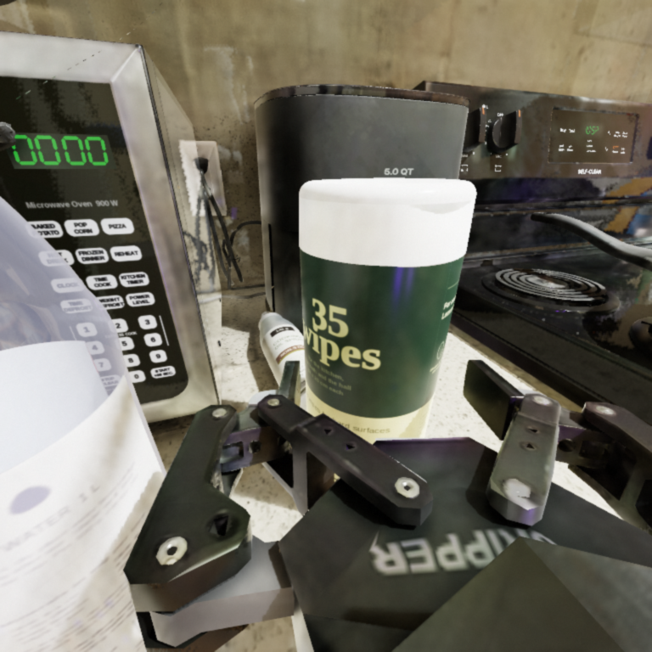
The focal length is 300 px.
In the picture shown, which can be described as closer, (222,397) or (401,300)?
(401,300)

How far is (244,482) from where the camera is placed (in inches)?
9.28

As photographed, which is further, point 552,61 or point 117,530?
point 552,61

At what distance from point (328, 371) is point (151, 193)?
15.5cm

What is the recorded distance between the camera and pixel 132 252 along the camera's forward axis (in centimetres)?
19.3

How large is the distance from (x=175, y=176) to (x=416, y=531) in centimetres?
24.0

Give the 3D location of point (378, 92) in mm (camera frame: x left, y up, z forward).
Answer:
(-51, 227, 289)

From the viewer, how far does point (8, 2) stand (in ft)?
0.250

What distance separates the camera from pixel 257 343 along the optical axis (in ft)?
1.396

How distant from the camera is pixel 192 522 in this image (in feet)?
0.212

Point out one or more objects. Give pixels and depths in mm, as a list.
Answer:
- black pan (561, 222): 463 mm

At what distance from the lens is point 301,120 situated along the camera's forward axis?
0.297m

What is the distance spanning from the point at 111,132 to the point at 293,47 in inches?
18.26

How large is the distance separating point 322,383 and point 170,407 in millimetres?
165

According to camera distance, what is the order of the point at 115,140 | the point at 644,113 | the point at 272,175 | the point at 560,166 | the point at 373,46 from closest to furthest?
the point at 115,140, the point at 272,175, the point at 373,46, the point at 560,166, the point at 644,113

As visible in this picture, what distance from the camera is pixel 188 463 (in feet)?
0.265

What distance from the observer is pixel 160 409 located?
25.3 centimetres

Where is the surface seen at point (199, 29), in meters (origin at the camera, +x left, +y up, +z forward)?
(0.184, 0.433, 0.433)
